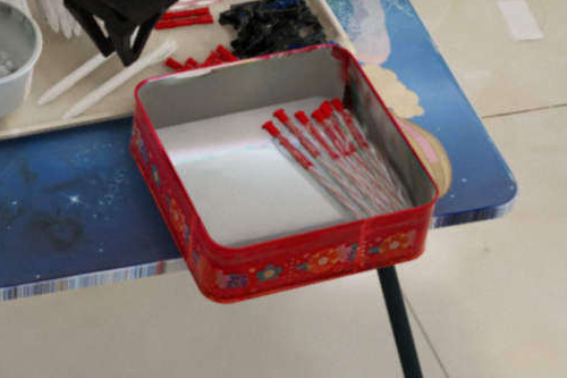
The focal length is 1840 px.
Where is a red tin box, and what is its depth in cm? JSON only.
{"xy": [265, 237], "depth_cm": 141.7}
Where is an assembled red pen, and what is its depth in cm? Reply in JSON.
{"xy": [332, 156], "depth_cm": 148.0}
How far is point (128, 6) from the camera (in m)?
1.421
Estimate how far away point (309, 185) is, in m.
1.462
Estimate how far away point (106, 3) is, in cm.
144.1
